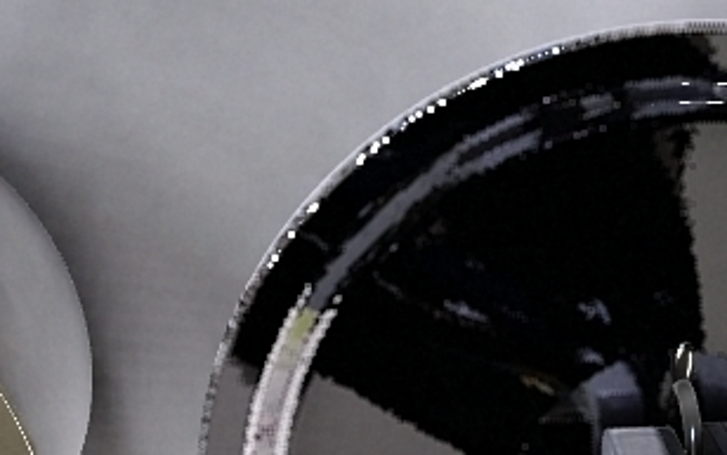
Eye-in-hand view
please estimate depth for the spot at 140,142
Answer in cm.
24.6 cm

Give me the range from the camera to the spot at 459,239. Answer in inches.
6.4 in

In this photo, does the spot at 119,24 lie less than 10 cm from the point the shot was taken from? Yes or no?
no

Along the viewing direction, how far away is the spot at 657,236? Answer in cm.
16.1 cm

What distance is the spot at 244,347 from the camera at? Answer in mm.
163 mm

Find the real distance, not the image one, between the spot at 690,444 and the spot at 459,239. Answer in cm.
3.0 cm

